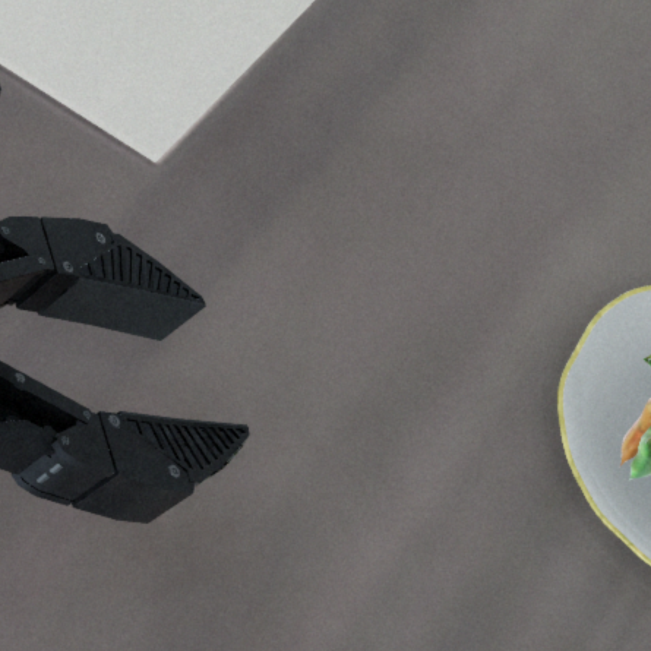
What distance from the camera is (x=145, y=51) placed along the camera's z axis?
681mm

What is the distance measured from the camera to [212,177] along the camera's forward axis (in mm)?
646

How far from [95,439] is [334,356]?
0.194 m

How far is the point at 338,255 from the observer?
24.88 inches

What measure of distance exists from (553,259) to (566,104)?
0.096 meters

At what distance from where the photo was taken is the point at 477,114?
685 mm

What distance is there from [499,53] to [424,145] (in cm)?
7.6

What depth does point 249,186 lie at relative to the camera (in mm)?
646

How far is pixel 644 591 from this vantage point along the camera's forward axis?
1.851ft

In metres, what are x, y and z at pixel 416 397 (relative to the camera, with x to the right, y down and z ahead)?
(0.040, 0.032, 0.598)

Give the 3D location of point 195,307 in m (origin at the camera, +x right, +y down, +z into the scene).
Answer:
(-0.051, -0.007, 0.515)

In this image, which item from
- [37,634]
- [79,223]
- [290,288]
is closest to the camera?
[79,223]

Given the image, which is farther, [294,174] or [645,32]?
[645,32]

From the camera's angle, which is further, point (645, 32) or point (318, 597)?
point (645, 32)

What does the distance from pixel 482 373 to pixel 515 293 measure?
48 millimetres

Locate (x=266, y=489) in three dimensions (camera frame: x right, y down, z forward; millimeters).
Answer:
(-25, 70, 567)

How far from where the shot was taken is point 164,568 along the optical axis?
0.543 m

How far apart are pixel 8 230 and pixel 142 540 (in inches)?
6.29

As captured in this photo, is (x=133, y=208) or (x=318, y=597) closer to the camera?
(x=318, y=597)

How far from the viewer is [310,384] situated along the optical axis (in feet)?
1.953

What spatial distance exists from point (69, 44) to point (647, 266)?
30.8cm

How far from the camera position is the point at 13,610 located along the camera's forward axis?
52.6cm

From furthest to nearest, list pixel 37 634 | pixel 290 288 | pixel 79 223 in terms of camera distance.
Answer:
pixel 290 288
pixel 37 634
pixel 79 223
